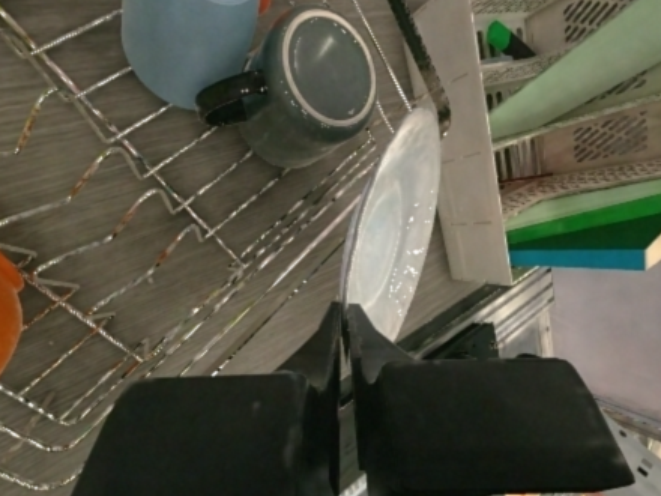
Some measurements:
Q: What's your best estimate of how long the dark gray mug at (332, 93) is, in centimetres? Format: JSON
A: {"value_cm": 11.5}
Q: Which sits in front relative to the camera, the bright green binder or the white plate at (376, 238)? Format: JSON
A: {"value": "white plate"}
